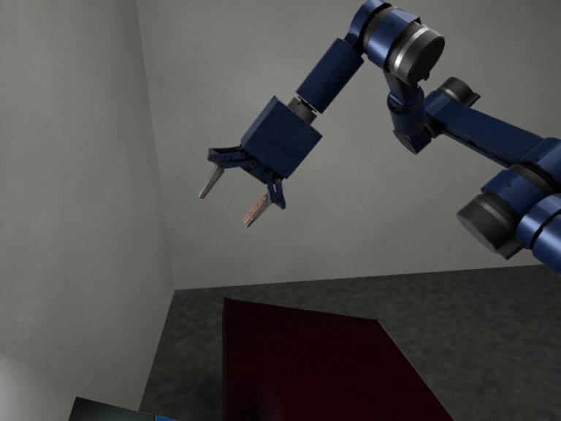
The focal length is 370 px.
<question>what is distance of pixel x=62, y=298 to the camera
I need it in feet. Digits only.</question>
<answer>3.4</answer>
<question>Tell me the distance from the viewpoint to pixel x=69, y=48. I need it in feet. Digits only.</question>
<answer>3.7</answer>
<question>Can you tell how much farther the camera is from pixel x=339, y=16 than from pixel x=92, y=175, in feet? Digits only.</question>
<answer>2.6</answer>
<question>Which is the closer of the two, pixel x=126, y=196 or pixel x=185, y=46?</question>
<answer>pixel x=126, y=196</answer>
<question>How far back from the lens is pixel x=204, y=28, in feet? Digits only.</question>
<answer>6.6</answer>
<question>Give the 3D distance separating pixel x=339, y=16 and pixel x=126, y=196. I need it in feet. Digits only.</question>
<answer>4.9</answer>
